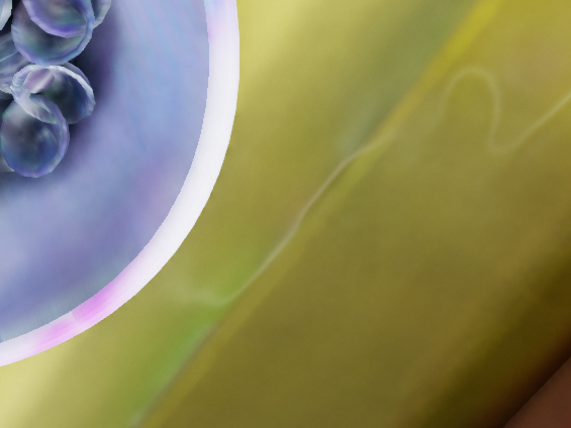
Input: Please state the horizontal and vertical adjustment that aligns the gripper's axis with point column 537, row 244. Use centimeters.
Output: 7.2 cm to the right; 6.7 cm down
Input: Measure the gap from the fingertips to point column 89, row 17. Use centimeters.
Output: approx. 7.0 cm
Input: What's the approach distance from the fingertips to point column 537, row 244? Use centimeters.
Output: approx. 8.6 cm
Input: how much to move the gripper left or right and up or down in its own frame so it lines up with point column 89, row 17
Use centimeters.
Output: 2.3 cm to the left; 1.1 cm down
